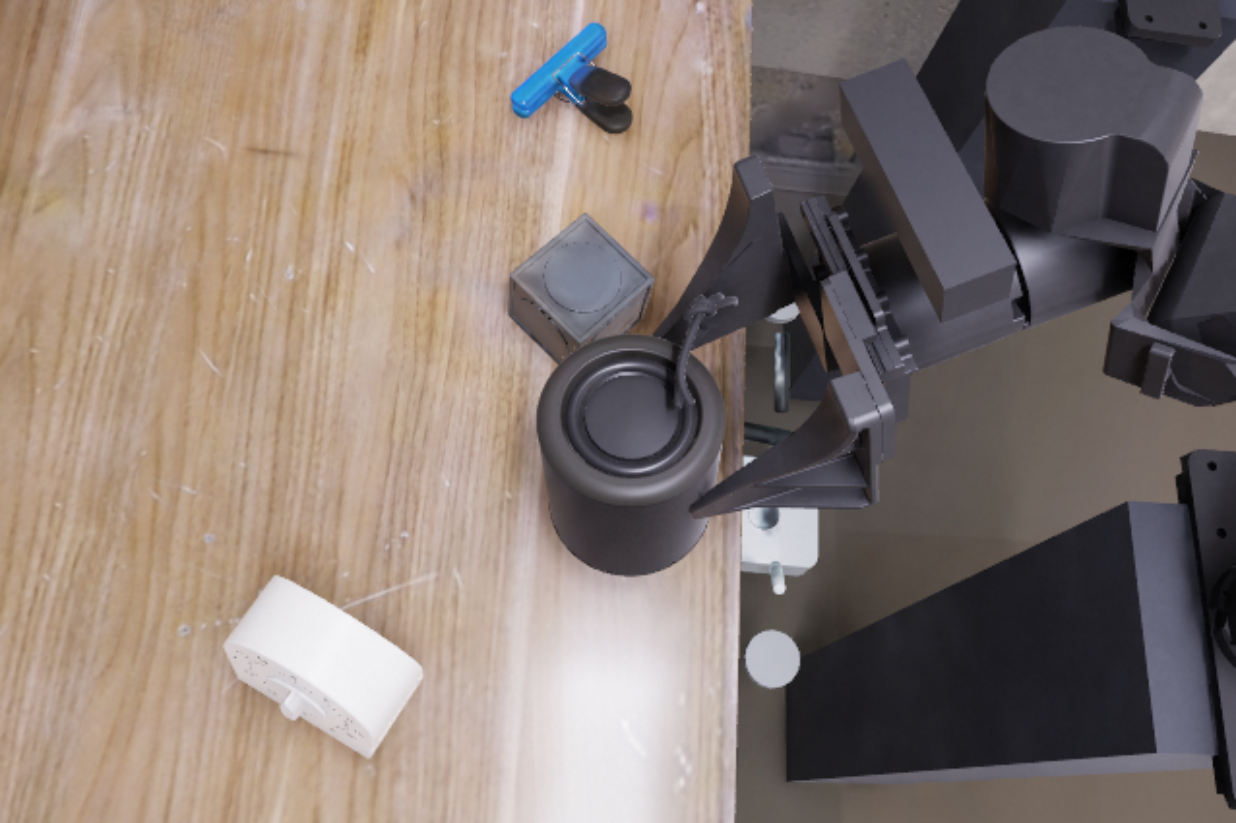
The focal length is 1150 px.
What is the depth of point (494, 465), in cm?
61.5
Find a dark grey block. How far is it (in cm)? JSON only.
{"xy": [551, 299], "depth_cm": 59.7}
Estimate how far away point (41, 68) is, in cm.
65.1
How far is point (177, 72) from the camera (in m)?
0.664
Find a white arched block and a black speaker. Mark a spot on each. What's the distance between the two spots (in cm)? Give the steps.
White arched block: at (318, 670), depth ~ 48.5 cm
Black speaker: at (620, 496), depth ~ 46.7 cm
Gap across the image ~ 14.9 cm
Depth gap = 48.5 - 46.7 = 1.8 cm
Distance = sqrt(gap across the image**2 + depth gap**2) = sqrt(14.9**2 + 1.8**2) = 15.0 cm
